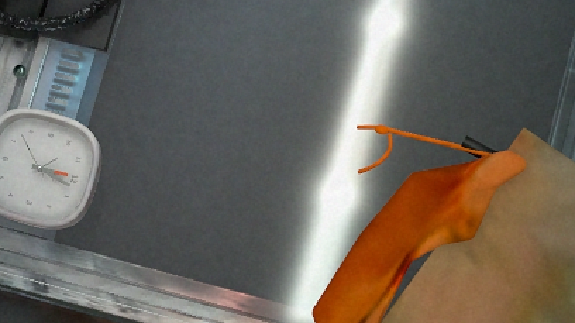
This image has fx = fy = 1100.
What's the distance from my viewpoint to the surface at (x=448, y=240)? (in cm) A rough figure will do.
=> 85 cm.
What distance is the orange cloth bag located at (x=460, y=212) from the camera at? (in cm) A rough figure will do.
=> 85 cm.
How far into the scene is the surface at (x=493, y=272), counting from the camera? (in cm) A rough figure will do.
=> 84 cm.
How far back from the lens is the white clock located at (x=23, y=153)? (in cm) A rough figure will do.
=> 87 cm.
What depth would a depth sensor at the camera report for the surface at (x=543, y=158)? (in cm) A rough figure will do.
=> 86 cm.
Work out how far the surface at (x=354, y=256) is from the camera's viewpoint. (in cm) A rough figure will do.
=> 87 cm.
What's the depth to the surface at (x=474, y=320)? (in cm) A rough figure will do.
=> 84 cm.
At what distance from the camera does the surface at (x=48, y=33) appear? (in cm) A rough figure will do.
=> 93 cm.
